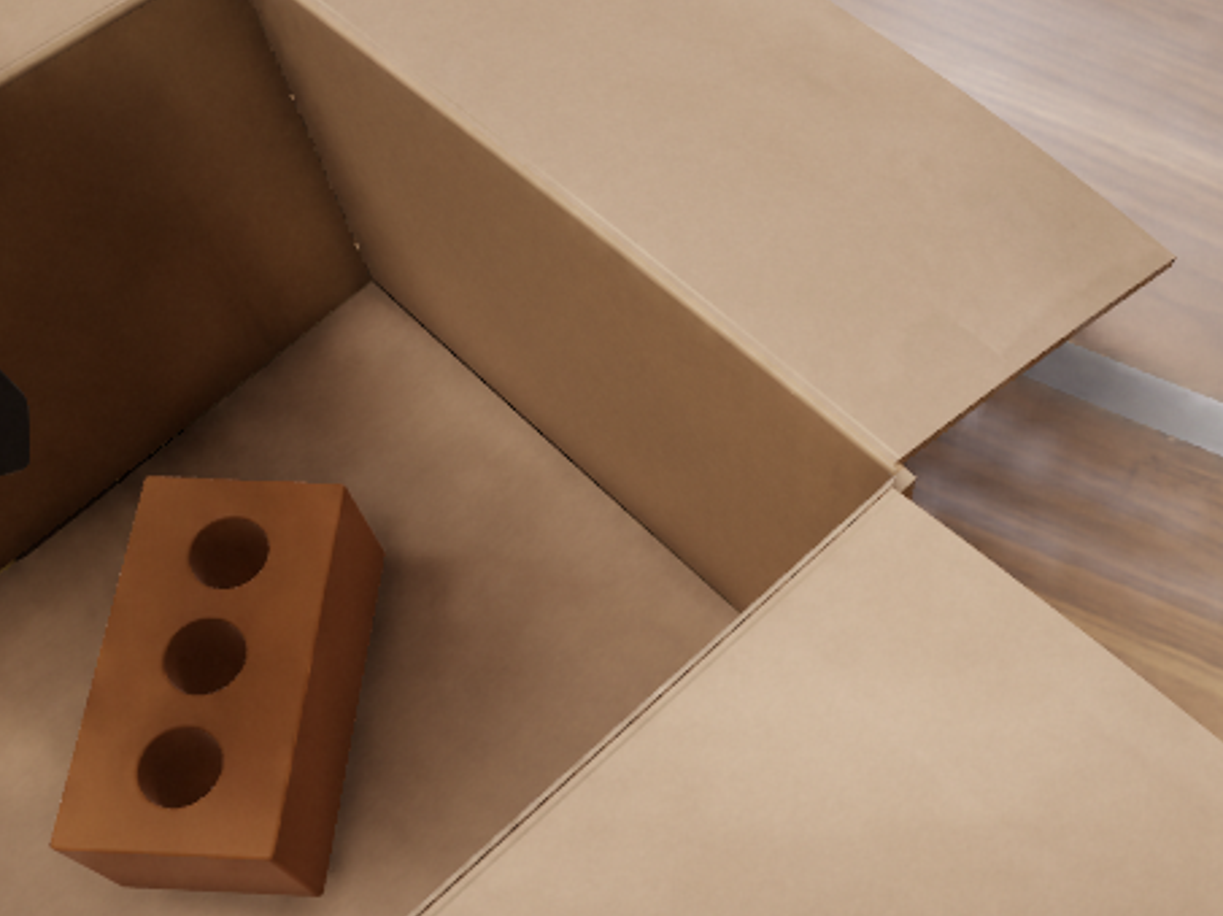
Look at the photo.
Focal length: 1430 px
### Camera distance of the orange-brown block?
381 mm.

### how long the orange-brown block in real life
104 mm.

